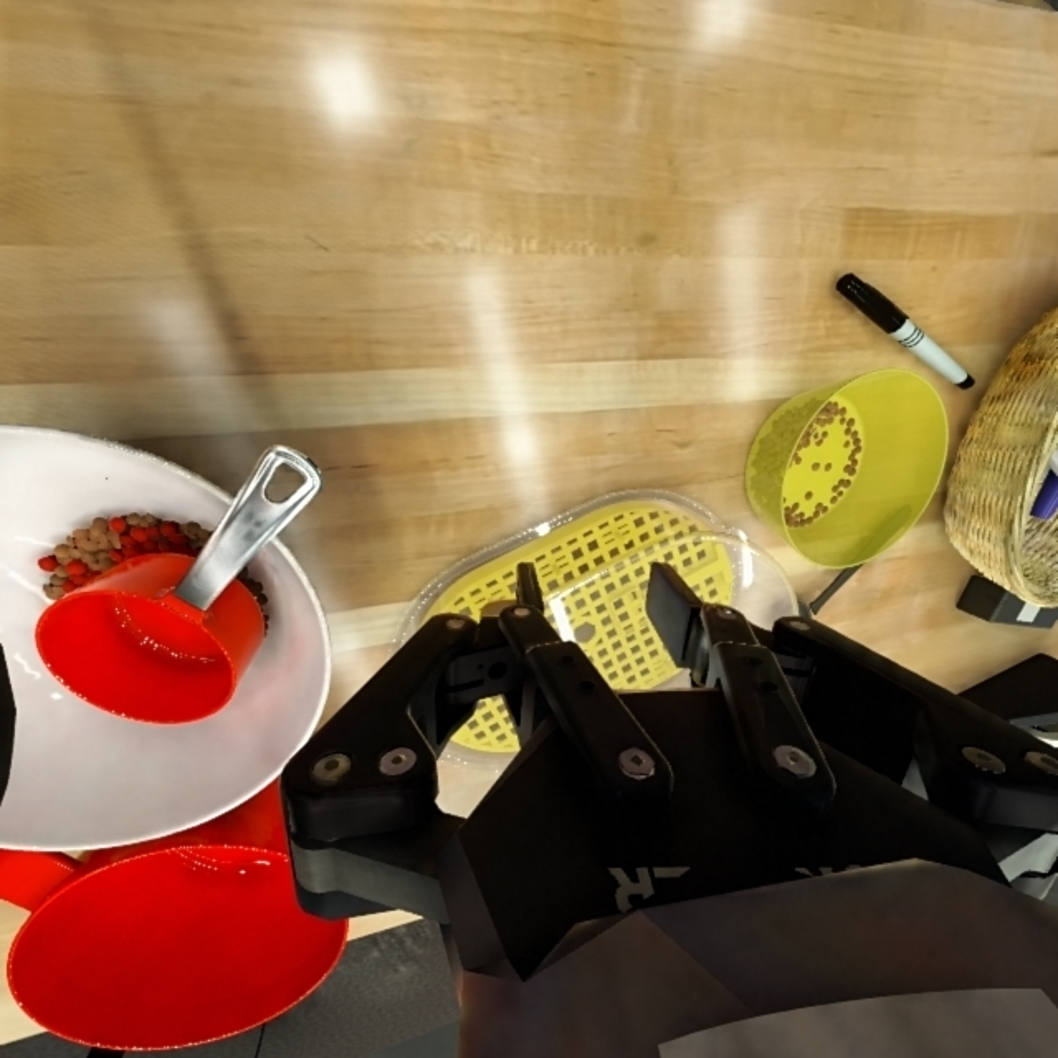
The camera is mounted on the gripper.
camera-to-red measuring cup at (179, 662) distance = 0.219 meters
the yellow bowl at (886, 420) camera depth = 0.289 meters
the yellow bowl at (886, 420) measured width = 0.120 meters
